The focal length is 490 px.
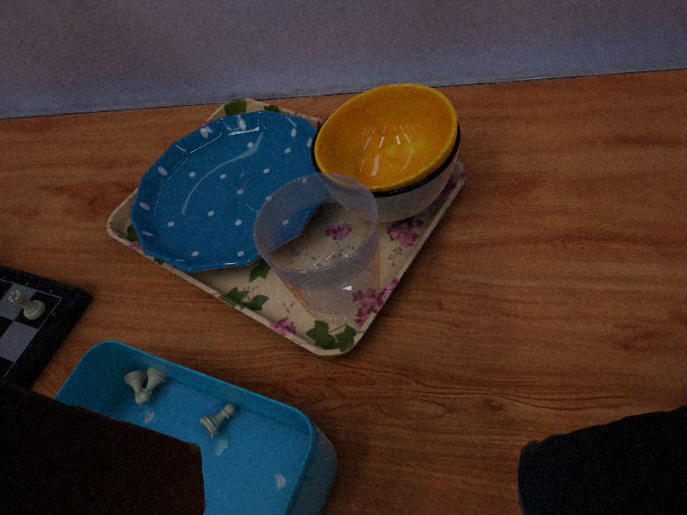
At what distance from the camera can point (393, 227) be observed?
42.2cm

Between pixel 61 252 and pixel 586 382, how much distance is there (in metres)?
0.484

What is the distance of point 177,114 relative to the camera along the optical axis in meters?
0.592

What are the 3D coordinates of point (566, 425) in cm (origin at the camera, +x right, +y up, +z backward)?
(13.9, -10.5, -31.1)

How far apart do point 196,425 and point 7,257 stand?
0.314 meters

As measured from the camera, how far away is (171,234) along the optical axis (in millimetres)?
452

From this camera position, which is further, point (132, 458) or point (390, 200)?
point (390, 200)

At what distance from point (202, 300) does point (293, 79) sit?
0.310 m

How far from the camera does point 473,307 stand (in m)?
0.369

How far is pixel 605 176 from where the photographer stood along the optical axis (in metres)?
0.416

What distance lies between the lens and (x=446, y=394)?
0.336 metres

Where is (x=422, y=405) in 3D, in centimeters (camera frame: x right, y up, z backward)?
(5.3, -10.0, -33.5)

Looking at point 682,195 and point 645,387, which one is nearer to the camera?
point 645,387

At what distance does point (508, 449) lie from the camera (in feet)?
1.015

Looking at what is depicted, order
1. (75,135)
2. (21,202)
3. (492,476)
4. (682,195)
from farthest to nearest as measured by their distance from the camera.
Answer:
(75,135) → (21,202) → (682,195) → (492,476)

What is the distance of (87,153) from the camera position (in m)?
0.581

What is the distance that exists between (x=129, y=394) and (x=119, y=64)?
43.8 centimetres
